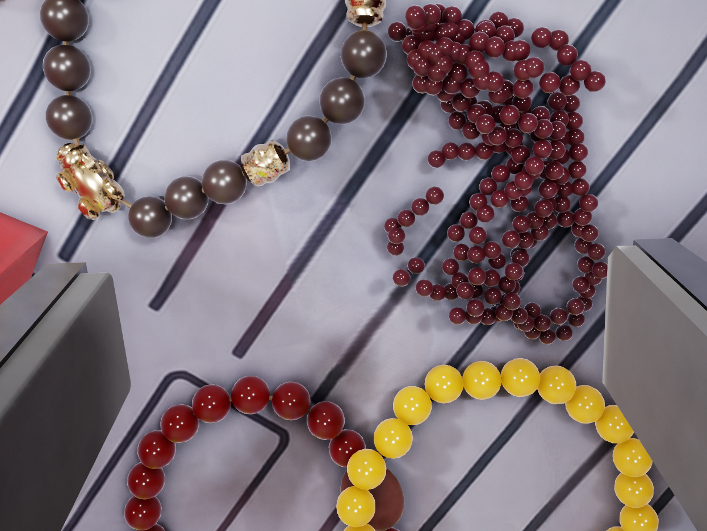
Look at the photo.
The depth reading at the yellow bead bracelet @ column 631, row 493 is 14.9 cm.
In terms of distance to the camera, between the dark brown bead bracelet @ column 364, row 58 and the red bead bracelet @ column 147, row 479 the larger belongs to the red bead bracelet.
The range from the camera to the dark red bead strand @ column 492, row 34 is 11.6 cm.
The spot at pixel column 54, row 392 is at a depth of 6.1 cm.
